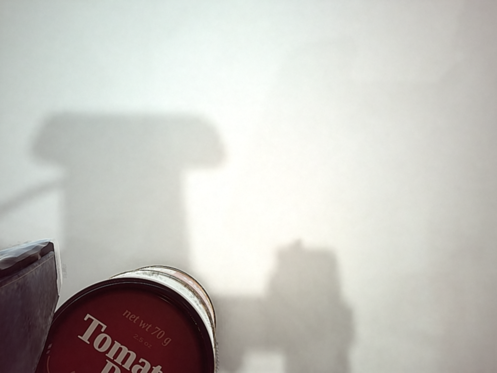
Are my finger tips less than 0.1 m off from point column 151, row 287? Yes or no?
yes

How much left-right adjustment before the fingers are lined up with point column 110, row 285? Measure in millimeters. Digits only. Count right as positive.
-49

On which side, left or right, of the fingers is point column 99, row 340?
left

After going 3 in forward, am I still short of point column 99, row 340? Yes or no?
no

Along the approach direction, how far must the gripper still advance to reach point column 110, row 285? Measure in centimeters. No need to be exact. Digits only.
4

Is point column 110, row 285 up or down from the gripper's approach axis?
down

